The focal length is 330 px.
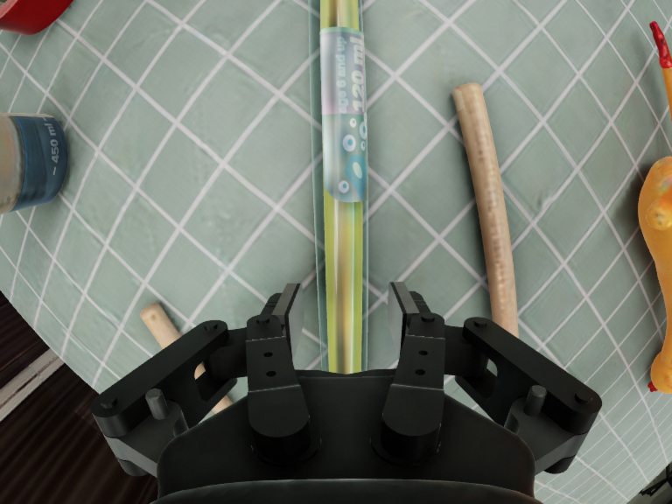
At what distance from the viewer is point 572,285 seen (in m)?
0.182

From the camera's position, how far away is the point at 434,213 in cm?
17.2

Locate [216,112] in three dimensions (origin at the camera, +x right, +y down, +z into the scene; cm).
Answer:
(-6.4, -7.5, 15.9)

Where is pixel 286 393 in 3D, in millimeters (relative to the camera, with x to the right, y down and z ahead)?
(-11, 30, 66)

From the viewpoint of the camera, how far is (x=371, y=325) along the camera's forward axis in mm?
191

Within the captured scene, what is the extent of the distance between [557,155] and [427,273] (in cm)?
10.8

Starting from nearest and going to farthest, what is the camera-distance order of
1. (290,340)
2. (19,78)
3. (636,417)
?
(290,340) → (19,78) → (636,417)

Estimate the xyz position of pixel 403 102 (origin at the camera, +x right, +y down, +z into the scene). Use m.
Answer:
(0.035, -0.077, 0.157)

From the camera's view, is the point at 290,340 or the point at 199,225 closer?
the point at 290,340

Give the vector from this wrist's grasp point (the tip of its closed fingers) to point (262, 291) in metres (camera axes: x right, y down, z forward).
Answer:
(-0.047, -0.002, 0.032)

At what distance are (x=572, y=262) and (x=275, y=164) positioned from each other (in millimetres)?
194

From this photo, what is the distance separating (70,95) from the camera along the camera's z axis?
0.153 meters

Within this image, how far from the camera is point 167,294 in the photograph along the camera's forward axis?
0.619ft

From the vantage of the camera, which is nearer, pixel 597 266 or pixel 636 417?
pixel 597 266

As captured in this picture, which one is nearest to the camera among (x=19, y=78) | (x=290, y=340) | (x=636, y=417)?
(x=290, y=340)

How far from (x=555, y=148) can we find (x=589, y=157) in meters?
0.029

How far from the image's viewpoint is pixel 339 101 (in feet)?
0.429

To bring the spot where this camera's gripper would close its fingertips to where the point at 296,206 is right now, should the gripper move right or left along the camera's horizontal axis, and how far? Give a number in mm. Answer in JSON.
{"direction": "left", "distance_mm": 26}

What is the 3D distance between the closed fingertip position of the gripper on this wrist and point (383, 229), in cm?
4.7

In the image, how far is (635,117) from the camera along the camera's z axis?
0.486 ft

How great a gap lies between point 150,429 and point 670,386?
1.212ft

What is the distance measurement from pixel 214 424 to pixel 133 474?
38 mm

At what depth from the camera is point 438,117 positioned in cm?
15.8

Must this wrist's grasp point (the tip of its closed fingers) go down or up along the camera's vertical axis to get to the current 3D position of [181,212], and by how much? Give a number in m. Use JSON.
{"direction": "up", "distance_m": 0.048}

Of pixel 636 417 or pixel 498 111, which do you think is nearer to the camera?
pixel 498 111

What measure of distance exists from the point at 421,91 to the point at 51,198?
245 millimetres

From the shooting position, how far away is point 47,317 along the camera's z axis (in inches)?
7.83
